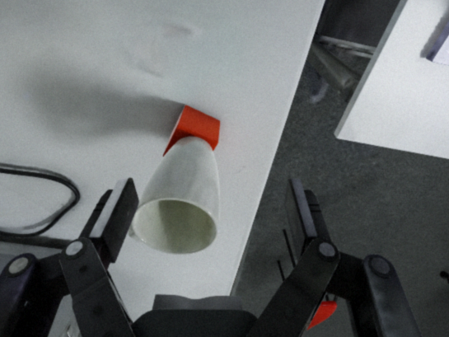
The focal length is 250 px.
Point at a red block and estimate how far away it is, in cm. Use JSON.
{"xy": [199, 127], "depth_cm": 28.8}
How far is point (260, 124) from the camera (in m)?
0.326
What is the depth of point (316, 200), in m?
0.129
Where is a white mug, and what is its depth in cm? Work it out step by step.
Pixel: (170, 228)
Endpoints: (166, 252), (205, 140)
Size in pixels = sqrt((205 - 166)^2 + (252 - 140)^2) = 119 px
Physical size ≈ 11.1 cm
Depth = focal length * physical size / size in pixels = 250 * 11.1 / 119 = 23.3 cm
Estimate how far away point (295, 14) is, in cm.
25.6
